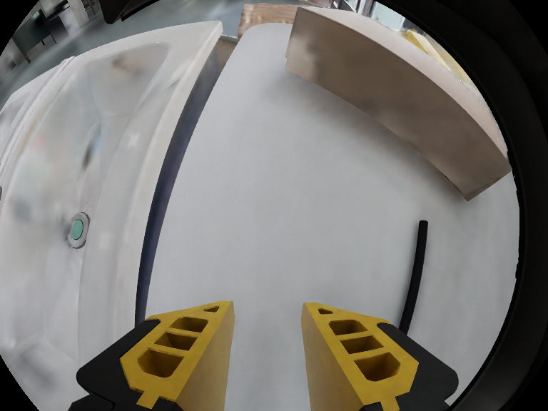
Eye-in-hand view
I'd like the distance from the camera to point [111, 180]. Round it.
0.15 metres.
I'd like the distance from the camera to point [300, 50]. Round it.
0.19 metres.
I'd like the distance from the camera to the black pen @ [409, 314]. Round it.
0.14 metres.
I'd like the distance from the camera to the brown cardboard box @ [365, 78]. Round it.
0.17 metres.
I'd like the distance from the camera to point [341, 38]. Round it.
0.16 metres.
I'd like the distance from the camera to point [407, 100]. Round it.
0.16 metres.
